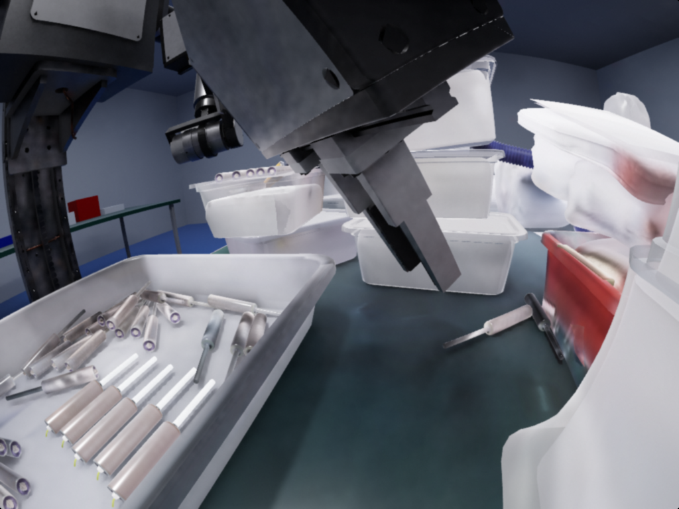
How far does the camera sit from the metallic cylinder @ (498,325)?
17.9 cm.
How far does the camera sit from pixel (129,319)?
21.0 cm.
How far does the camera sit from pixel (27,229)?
35.0 cm.
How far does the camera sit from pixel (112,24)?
25.6 cm.
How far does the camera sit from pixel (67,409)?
9.9 cm.
